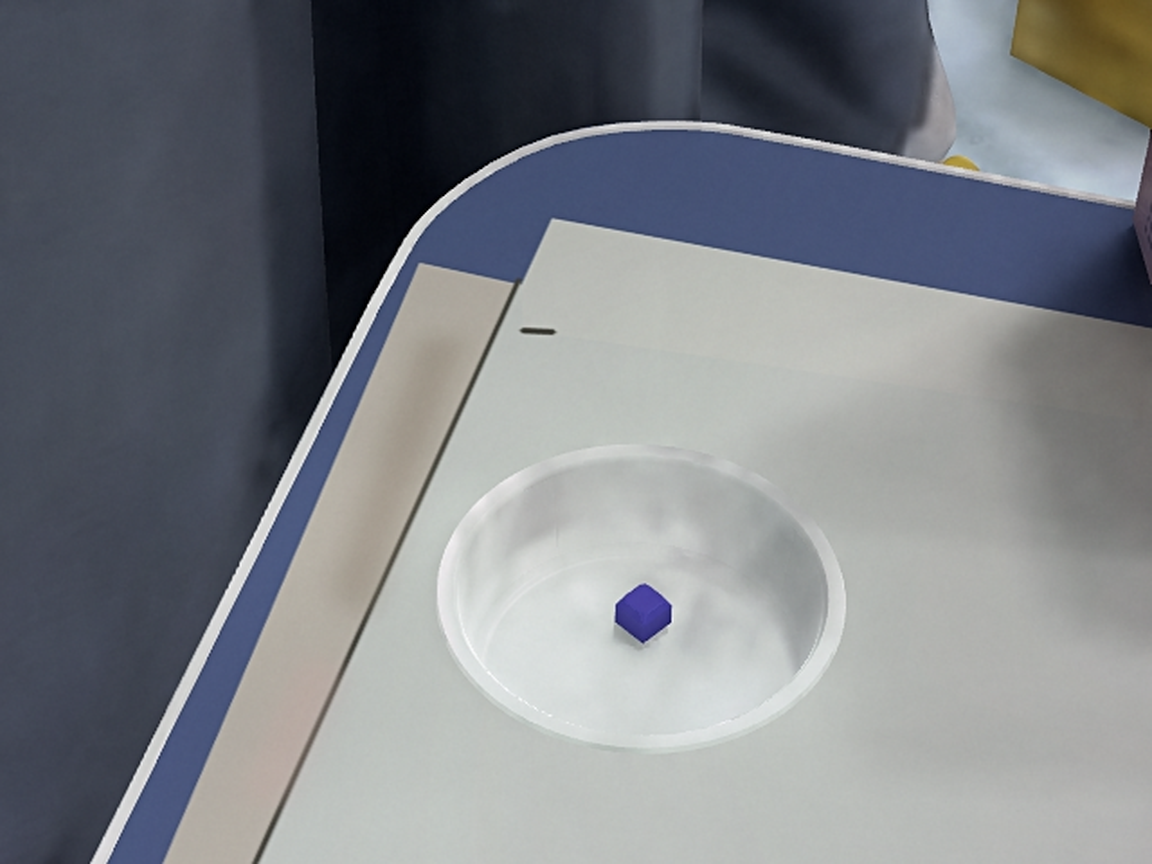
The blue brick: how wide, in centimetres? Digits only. 1.0
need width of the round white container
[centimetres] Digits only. 8.0
